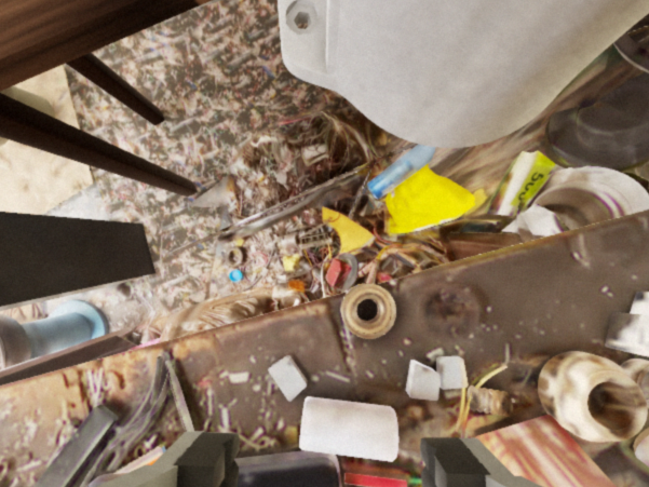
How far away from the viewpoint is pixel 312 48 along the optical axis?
139 millimetres

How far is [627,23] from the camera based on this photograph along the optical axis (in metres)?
0.090

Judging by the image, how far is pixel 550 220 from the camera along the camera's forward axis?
376mm

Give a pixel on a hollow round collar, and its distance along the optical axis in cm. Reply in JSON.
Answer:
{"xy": [602, 398], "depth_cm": 16.3}

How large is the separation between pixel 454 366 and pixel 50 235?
2.097 ft

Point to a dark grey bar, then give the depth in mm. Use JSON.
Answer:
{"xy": [66, 462], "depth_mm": 167}

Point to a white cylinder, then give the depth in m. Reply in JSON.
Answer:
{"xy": [363, 440], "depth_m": 0.143}

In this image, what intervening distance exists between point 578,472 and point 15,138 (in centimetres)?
56.7

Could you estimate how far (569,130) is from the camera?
15.19 inches

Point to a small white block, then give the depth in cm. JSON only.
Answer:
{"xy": [418, 378], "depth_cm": 16.5}

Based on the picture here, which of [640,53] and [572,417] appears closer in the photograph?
[572,417]

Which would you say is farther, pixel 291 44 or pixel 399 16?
pixel 291 44

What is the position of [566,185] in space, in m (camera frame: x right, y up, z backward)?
(0.369, 0.086, -0.420)

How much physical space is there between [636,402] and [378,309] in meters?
0.149

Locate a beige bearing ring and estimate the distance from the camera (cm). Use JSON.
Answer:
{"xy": [381, 300], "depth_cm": 17.3}

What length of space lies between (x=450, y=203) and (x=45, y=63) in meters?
0.594

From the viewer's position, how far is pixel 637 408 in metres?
0.148

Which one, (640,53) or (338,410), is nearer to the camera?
(338,410)

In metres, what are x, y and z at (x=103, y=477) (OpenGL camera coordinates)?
(-0.146, -0.155, -0.164)

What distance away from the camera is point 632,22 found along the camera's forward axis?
91mm

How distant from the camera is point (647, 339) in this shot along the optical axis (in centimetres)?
15.9

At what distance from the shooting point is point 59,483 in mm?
165
